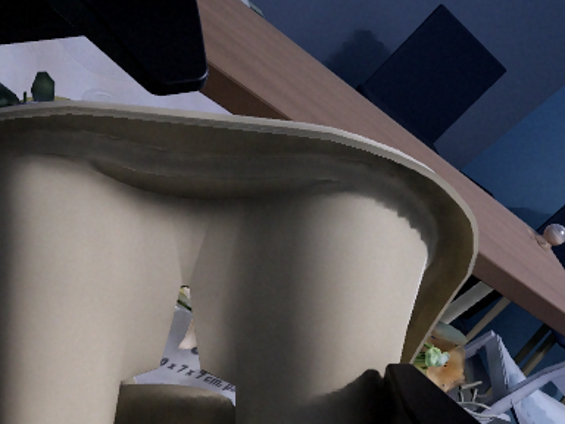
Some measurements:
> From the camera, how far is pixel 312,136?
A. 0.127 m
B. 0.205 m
A
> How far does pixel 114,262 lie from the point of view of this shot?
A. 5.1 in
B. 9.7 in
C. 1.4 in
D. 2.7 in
A
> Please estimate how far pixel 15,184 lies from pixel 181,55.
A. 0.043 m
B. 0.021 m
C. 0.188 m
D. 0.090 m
A
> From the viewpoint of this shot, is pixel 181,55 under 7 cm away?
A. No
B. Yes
A
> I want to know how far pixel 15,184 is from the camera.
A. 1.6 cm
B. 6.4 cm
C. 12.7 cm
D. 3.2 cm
C
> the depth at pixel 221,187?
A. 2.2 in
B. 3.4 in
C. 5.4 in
C
